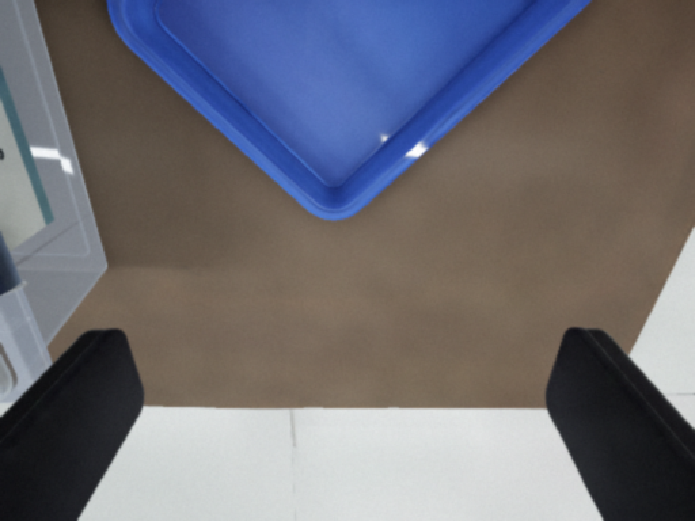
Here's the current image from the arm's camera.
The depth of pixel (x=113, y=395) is 0.073 m.
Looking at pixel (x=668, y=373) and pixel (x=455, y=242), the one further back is pixel (x=668, y=373).
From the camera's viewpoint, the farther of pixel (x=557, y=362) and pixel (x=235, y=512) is pixel (x=235, y=512).
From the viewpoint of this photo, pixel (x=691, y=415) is 0.592 m away.
